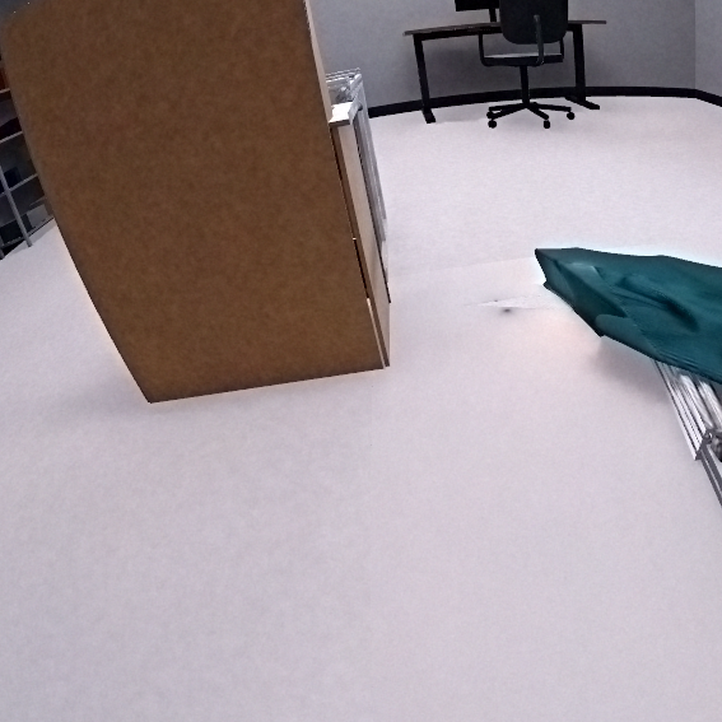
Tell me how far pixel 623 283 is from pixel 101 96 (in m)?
1.107

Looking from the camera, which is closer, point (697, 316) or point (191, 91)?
point (191, 91)

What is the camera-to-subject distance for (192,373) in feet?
3.550

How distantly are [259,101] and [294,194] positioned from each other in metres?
0.180

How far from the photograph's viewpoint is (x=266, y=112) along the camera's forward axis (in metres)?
0.729

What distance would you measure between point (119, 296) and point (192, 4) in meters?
0.606

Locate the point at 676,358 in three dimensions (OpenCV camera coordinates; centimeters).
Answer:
(55.2, -0.4, 71.6)

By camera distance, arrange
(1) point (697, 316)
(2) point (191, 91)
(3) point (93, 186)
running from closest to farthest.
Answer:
(2) point (191, 91), (1) point (697, 316), (3) point (93, 186)

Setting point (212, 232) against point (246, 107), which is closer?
point (246, 107)

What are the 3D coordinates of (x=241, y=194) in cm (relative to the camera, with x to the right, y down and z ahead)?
(-22.3, -29.8, 82.0)

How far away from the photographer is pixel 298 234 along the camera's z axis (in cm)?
86.7

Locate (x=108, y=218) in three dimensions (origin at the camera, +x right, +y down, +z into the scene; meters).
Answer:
(-0.513, -0.278, 0.850)

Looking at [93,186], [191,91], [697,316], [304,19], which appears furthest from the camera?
[93,186]

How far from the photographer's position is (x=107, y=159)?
0.777 meters

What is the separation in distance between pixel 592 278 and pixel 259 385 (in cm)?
78.6

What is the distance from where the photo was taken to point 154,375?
1.090 meters

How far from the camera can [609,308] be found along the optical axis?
2.901 ft

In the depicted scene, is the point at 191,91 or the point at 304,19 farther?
the point at 191,91

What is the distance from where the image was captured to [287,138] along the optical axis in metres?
0.756

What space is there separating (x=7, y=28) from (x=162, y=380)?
0.865 metres

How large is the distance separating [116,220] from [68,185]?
5.30 inches

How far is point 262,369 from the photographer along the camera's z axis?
1066 mm

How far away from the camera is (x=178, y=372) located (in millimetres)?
1082
